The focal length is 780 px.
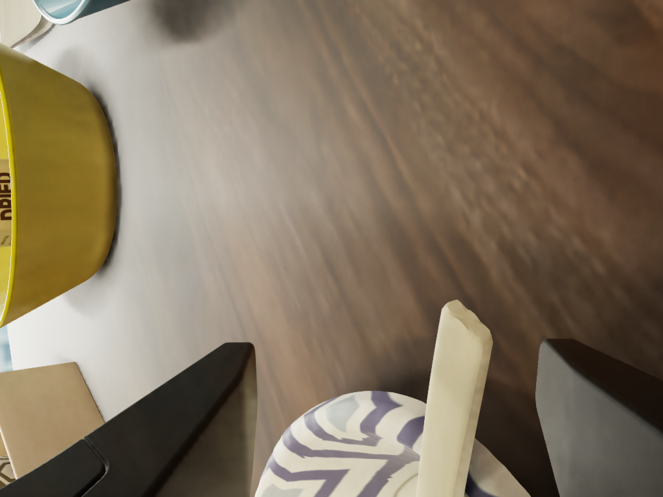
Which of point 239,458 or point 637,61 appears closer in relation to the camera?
point 239,458

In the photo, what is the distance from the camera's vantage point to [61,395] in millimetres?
524

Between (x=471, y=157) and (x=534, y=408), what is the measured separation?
2.75 inches

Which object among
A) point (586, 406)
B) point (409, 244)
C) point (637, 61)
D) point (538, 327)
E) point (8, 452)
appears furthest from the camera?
point (8, 452)

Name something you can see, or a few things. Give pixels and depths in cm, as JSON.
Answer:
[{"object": "spoon", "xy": [450, 431], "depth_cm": 14.5}]

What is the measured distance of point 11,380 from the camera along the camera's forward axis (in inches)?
20.69

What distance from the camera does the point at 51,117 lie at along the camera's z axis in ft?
1.382

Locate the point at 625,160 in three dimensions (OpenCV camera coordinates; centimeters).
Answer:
(6.7, -2.0, 17.7)

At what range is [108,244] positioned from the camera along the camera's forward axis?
0.464 m

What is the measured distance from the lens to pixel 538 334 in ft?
0.662

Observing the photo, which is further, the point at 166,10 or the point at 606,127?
the point at 166,10

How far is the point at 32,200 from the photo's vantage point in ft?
1.326

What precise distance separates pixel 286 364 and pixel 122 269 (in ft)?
0.628

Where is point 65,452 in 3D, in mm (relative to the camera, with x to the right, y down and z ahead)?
(-24, 18, 70)

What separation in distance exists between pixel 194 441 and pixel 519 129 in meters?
0.151

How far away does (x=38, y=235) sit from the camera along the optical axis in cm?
41.3

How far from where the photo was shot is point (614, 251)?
0.181 m

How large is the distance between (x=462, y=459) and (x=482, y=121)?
0.100 metres
